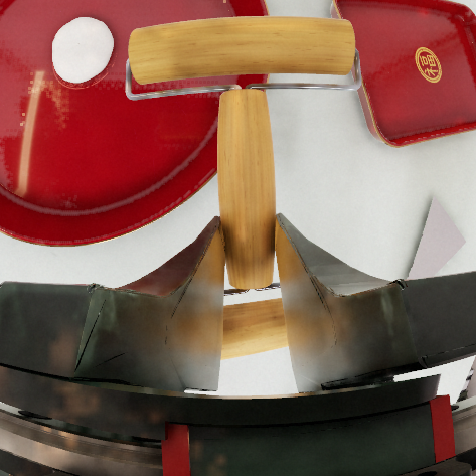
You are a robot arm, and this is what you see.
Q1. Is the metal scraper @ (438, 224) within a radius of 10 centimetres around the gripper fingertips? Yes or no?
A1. no

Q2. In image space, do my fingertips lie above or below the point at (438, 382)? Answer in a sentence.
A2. The fingertips appear above the point at (438, 382) in the picture.

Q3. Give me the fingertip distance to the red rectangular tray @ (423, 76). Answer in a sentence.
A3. The Euclidean distance from the gripper fingertips to the red rectangular tray @ (423, 76) is 27.6 centimetres.

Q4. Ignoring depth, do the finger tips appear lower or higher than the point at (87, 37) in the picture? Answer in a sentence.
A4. The finger tips are lower in the picture.

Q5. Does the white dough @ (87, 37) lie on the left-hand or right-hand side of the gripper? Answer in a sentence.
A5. Relative to my fingers, the white dough @ (87, 37) is on my left.

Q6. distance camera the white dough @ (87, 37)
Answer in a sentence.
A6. The distance between the camera and the white dough @ (87, 37) comes out to 18.3 centimetres.

